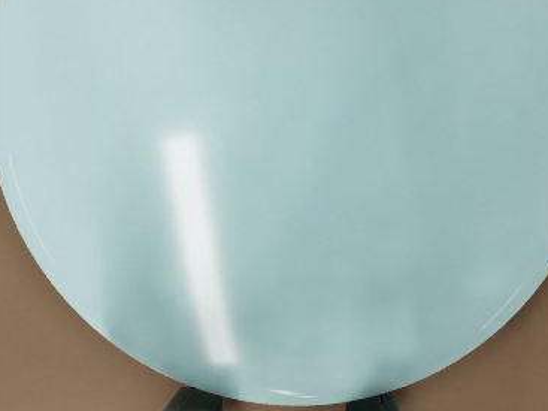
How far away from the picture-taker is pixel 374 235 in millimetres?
126

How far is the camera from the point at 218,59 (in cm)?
11.8

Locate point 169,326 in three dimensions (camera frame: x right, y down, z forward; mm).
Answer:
(-31, 37, 140)

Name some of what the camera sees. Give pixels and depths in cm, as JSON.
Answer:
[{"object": "light blue plate", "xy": [193, 69], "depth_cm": 11.9}]

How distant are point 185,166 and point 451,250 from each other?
7.8 cm

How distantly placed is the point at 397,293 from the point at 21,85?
4.61 inches

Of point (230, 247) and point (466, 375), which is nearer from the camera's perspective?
point (230, 247)

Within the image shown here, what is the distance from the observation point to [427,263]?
12.6 cm

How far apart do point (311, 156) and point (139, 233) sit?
0.05 meters

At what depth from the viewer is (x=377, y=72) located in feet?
0.38

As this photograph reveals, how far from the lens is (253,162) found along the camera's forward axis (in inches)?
4.89

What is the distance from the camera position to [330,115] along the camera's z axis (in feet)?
0.39

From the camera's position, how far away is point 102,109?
4.90 inches

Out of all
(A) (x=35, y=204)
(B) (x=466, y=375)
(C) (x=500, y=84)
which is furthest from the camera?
(B) (x=466, y=375)

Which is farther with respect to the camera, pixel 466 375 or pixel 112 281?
pixel 466 375

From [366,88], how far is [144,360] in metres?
0.11

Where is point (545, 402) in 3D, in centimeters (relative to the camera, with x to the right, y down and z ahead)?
(10.1, 7.3, 16.0)

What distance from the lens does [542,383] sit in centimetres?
15.8
